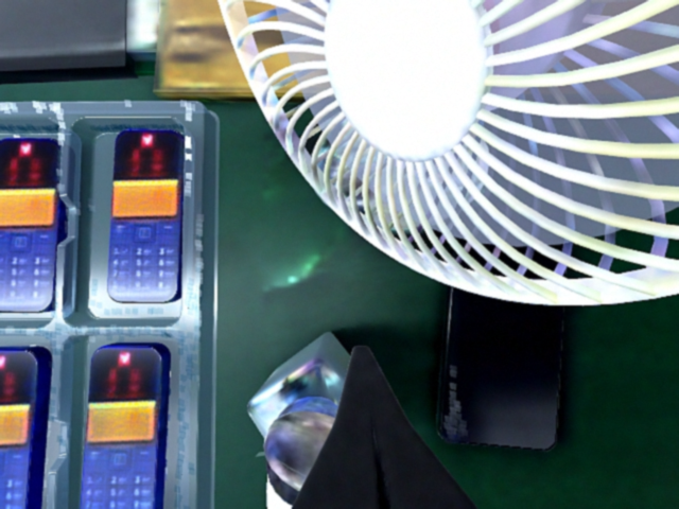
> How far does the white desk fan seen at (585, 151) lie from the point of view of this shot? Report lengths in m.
0.054
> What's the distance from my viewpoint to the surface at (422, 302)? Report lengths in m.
0.235
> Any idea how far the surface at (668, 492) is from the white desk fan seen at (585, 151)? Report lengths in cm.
33.4
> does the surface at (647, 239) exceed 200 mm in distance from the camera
Yes.
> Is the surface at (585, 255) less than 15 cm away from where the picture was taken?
No.
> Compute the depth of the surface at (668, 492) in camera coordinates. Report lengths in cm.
22.8
